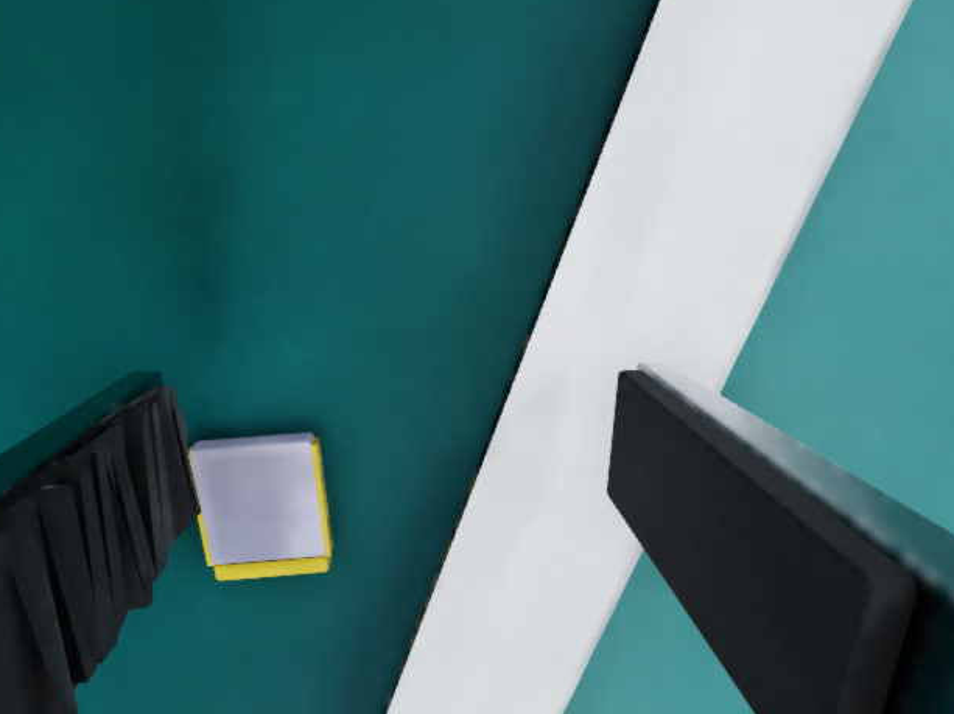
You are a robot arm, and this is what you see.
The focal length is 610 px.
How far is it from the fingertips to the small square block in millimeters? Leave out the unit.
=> 45
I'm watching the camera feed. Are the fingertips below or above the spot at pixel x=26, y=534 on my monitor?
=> above
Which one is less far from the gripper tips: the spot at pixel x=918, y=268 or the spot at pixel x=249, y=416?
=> spot at pixel x=249, y=416
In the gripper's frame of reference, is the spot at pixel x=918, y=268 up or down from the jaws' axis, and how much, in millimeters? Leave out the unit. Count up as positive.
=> 19
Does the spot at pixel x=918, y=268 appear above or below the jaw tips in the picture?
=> above
